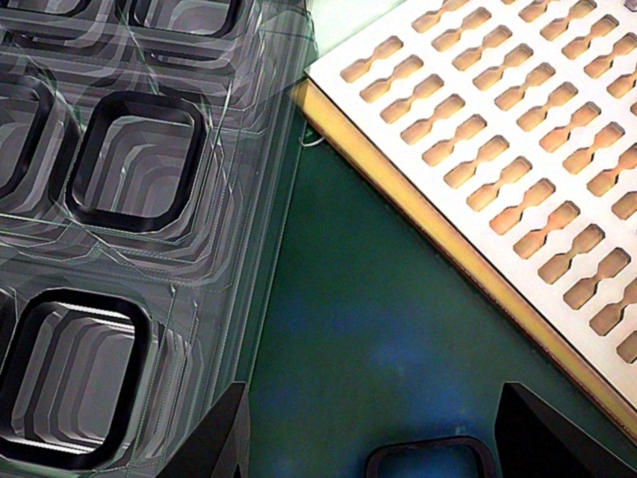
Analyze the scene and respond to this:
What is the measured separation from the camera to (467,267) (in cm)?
24.6

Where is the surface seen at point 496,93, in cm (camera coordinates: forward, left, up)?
(27.1, -8.6, 7.0)

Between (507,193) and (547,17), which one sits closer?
(507,193)

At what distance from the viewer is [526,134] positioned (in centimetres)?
26.4

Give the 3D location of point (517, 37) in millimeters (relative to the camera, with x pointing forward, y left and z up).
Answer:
(282, -100, 101)

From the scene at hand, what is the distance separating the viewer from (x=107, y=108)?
196 mm

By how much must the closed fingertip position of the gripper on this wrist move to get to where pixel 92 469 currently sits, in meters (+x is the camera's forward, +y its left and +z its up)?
(0.046, 0.074, -0.032)

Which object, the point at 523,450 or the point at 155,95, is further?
the point at 155,95

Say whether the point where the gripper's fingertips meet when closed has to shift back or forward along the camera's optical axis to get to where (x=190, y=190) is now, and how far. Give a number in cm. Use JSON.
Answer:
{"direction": "forward", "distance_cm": 7.6}

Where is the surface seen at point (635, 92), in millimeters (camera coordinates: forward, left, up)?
(271, -153, 71)

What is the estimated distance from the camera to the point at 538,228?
249mm

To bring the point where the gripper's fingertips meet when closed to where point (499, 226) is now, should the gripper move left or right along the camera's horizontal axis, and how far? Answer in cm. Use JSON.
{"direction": "right", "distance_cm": 7.1}

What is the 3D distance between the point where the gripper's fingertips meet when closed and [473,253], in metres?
0.150

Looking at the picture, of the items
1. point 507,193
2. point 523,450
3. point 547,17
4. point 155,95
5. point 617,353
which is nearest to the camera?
point 523,450

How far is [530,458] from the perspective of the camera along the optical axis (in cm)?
9.5

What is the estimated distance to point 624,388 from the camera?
0.226 m

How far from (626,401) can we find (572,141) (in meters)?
0.117

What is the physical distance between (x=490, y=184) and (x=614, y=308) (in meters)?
0.075

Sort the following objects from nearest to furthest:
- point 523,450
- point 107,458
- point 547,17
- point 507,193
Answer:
point 523,450
point 107,458
point 507,193
point 547,17

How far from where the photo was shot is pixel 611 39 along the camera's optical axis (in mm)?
281

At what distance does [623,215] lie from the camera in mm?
254

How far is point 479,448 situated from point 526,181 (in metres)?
0.119

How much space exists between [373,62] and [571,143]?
10.2cm

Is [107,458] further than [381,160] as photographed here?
No

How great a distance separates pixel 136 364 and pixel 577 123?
0.742 feet

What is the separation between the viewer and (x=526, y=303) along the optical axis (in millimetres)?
241

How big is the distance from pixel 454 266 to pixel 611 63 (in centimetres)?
13.4
